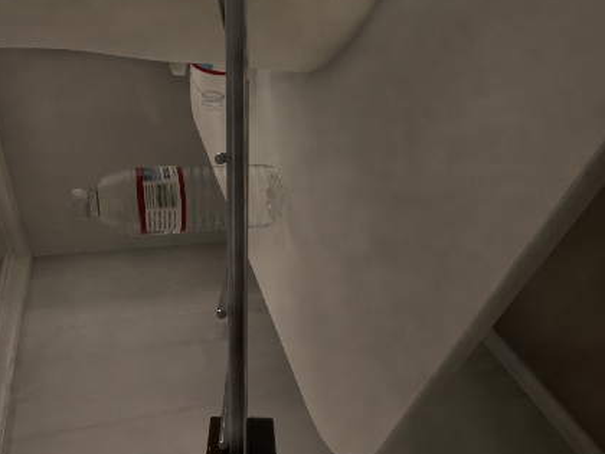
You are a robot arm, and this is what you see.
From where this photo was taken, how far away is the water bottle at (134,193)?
Approximately 34.9cm.

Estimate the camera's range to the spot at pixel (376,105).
Approximately 26.6cm.

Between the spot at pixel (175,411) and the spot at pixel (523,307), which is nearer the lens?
The spot at pixel (175,411).

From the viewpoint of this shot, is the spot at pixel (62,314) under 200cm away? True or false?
True.

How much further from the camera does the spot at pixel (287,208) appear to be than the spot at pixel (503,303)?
Approximately 20.7cm.

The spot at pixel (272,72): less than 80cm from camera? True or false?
True.

